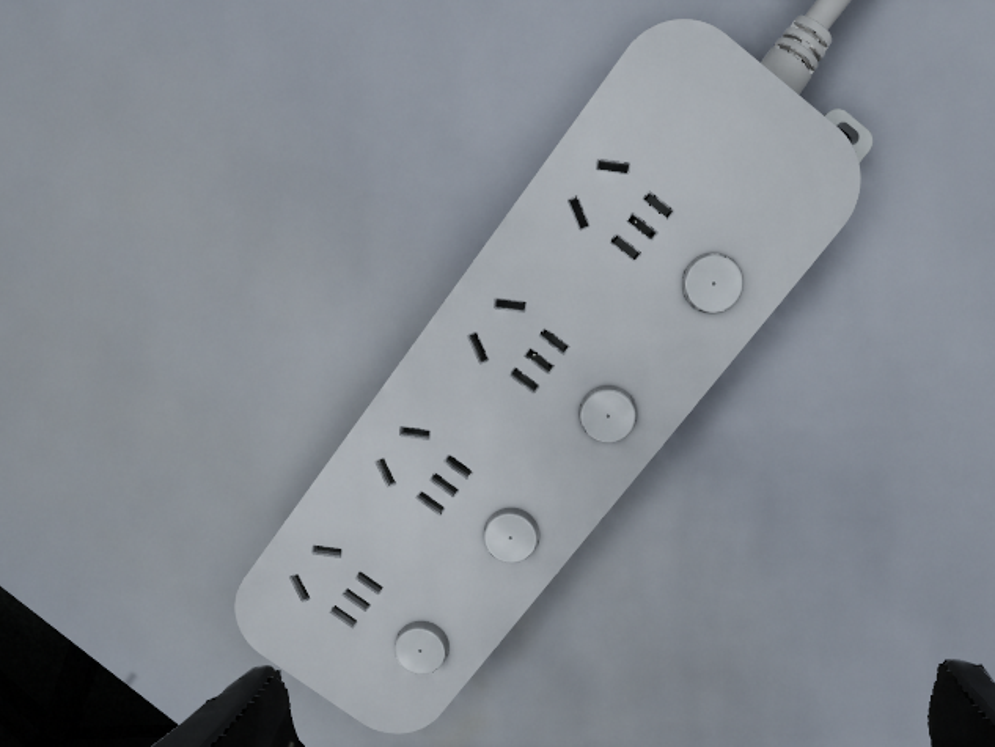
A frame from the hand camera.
Teleop here, how wide is the white power strip so I can set the jaws (centimetres)? No need to be exact.

approximately 7 centimetres

I'm curious how long the white power strip is. (Unit: centimetres) No need to be exact.

approximately 22 centimetres

Give the depth of the white power cord relative to the camera. (Unit: centimetres) No need to be exact.

approximately 16 centimetres

